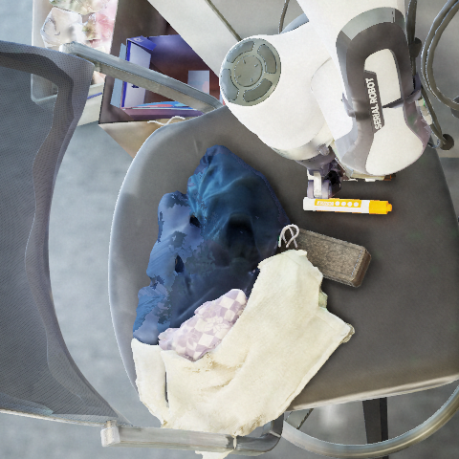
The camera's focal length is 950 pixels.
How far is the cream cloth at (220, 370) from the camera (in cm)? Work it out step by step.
Physical size ≈ 26.5 cm
Edge pixels: (151, 413), (325, 307)
Size in the image = sqrt((325 - 151)^2 + (413 - 307)^2) = 204 px
Depth = focal length * physical size / size in the image = 950 * 26.5 / 204 = 123.4 cm
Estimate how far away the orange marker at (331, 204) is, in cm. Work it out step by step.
Physical size ≈ 9.2 cm
Edge pixels: (303, 203), (368, 206)
Size in the image = sqrt((368 - 303)^2 + (206 - 203)^2) = 65 px
Depth = focal length * physical size / size in the image = 950 * 9.2 / 65 = 134.5 cm
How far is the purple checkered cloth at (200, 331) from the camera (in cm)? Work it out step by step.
Physical size ≈ 11.4 cm
Edge pixels: (173, 350), (248, 299)
Size in the image = sqrt((248 - 173)^2 + (350 - 299)^2) = 91 px
Depth = focal length * physical size / size in the image = 950 * 11.4 / 91 = 119.0 cm
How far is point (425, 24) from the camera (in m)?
1.525
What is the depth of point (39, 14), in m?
2.400
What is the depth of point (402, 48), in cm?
79.3
